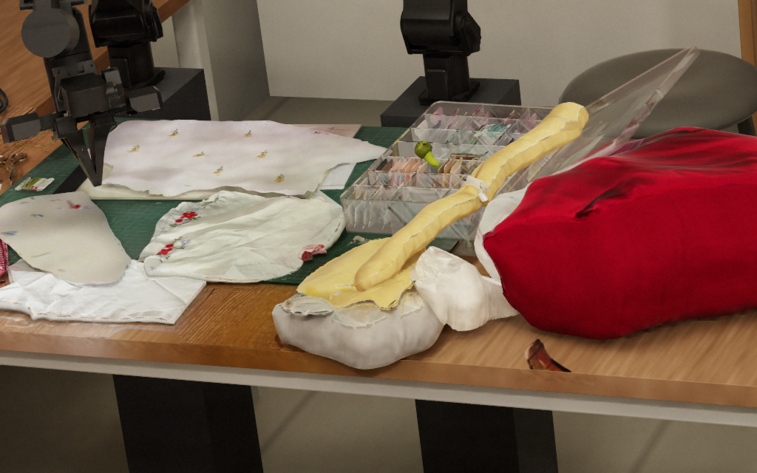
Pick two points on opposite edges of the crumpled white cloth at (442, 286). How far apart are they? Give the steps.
Physical span: about 11.1 cm
Edge pixels: (411, 268), (499, 318)
Span in the image = sqrt((499 - 411)^2 + (318 - 268)^2) = 101 px
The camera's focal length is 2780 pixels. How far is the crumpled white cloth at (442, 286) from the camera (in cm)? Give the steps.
Distance from the camera = focal length * physical span / span in the image = 2780 * 11.1 / 101 = 305.5 cm
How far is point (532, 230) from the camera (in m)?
2.88
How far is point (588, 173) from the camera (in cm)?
293.4
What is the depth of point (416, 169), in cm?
327.6
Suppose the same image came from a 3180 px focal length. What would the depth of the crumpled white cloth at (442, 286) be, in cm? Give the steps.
Distance from the camera = focal length * physical span / span in the image = 3180 * 11.1 / 101 = 349.5 cm
